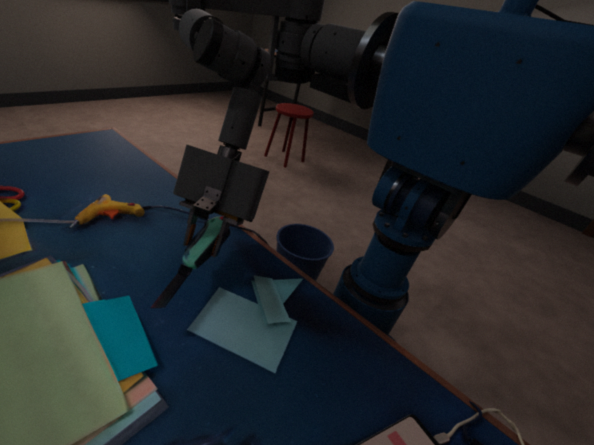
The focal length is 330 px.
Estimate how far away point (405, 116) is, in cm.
54.2
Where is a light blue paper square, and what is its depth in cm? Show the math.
Location: (236, 334)
Opposite edges: (203, 307), (286, 347)
Size in pixels = √((286 − 203)² + (347 − 307)²) = 92 px
Physical size ≈ 14.8 cm
Depth = focal length × physical size ÷ size in pixels = 330 × 14.8 ÷ 92 = 53.1 cm
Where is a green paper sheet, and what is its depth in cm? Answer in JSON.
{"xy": [51, 371], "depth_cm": 41.7}
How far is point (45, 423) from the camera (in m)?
0.37
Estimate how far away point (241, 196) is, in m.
0.51
